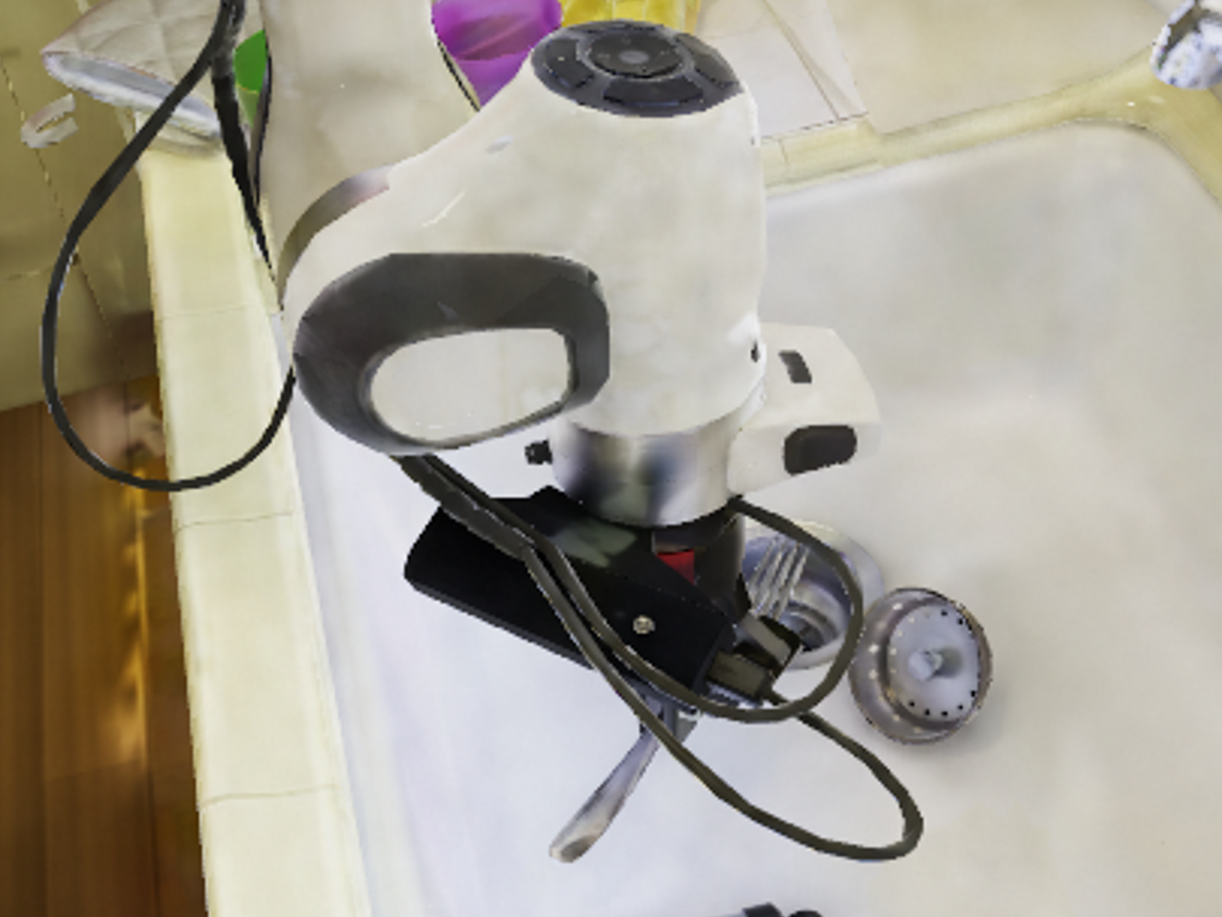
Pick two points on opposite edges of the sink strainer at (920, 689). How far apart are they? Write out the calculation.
Actual size ≈ 7.9 cm
Edge pixels: (920, 588), (920, 745)
Size in the image = 745 - 588 = 157 px
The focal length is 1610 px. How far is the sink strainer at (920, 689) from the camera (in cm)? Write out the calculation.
Depth = focal length · actual size / size in the image = 1610 · 7.9 / 157 = 81.0 cm
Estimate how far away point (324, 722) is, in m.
0.657
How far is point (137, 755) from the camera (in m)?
1.851
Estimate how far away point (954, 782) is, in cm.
80.6
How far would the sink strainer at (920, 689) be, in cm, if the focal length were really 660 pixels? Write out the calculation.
Depth = focal length · actual size / size in the image = 660 · 7.9 / 157 = 33.2 cm
